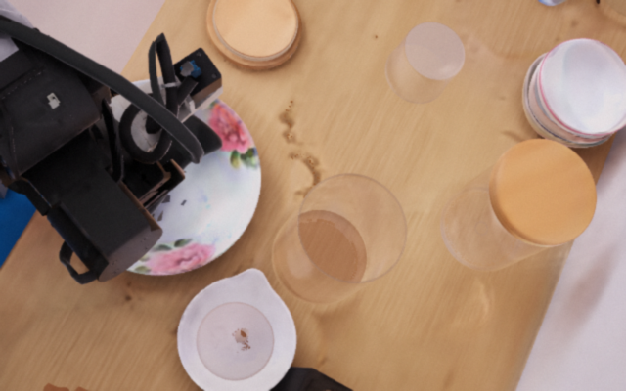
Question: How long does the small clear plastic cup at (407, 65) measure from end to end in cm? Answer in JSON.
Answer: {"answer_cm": 9.4}

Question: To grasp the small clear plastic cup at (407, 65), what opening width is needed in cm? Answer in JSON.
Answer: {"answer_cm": 6.7}

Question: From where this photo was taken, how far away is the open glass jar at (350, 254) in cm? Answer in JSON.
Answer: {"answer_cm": 93.7}

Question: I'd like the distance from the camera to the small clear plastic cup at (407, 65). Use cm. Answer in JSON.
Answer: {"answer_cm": 94.3}

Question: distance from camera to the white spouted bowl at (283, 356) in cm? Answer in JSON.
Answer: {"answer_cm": 87.1}

